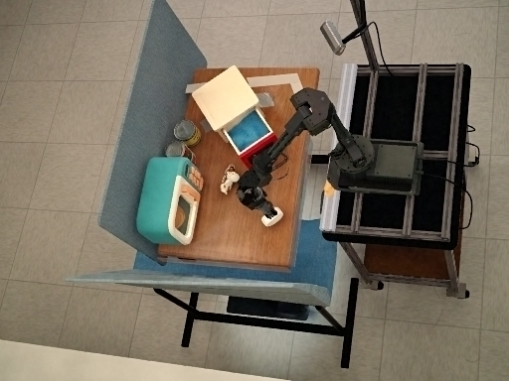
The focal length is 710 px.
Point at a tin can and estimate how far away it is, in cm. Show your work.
Pixel: (187, 127)
Edges: (178, 123), (198, 143)
Apparent size = sqrt((198 - 178)^2 + (143 - 123)^2) = 28 px
Physical size: about 8.3 cm
Distance from the camera = focal length * physical size / apparent size = 710 * 8.3 / 28 = 210.5 cm
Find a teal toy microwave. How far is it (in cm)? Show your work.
Pixel: (168, 205)
Edges: (161, 243), (178, 156)
Apparent size = sqrt((178 - 161)^2 + (243 - 156)^2) = 89 px
Physical size: about 23.9 cm
Distance from the camera = focal length * physical size / apparent size = 710 * 23.9 / 89 = 190.7 cm
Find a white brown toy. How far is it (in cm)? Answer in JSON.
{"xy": [234, 177], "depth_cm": 194.7}
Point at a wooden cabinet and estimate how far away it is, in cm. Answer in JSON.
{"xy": [215, 106], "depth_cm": 196.0}
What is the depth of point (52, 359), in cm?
187.8
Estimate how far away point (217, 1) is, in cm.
307.7
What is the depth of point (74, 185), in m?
2.953
